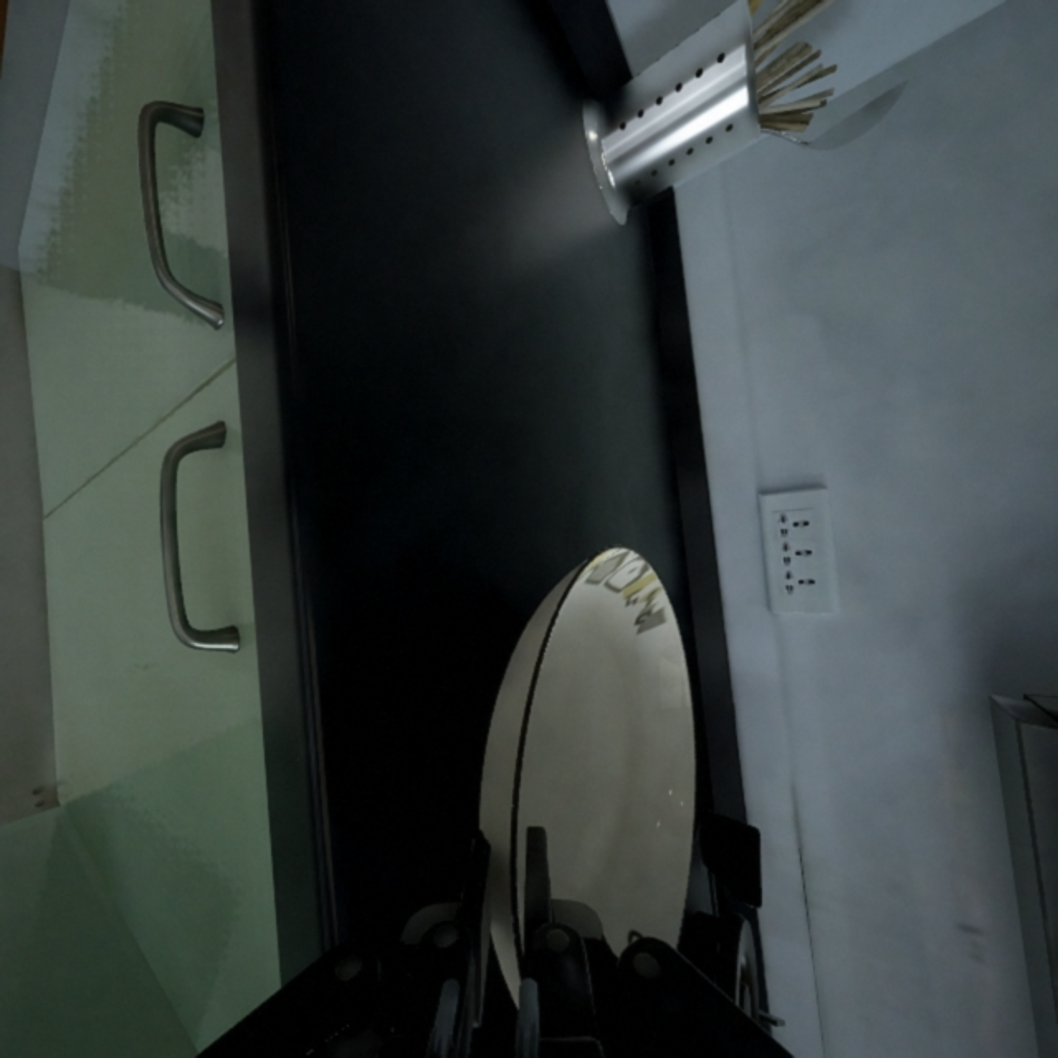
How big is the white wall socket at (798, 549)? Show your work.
Physical size ≈ 15.6 cm
Opposite edges: (792, 489), (806, 612)
Size in the image = √((806 - 792)² + (612 - 489)²) = 124 px
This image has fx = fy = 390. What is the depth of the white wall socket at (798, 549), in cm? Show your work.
Distance = focal length × physical size / size in the image = 390 × 15.6 / 124 = 49.1 cm
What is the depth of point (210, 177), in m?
0.192
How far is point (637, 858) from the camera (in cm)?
22.3
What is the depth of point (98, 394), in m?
0.338
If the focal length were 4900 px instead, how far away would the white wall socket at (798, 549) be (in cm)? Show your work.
Distance = focal length × physical size / size in the image = 4900 × 15.6 / 124 = 616.5 cm
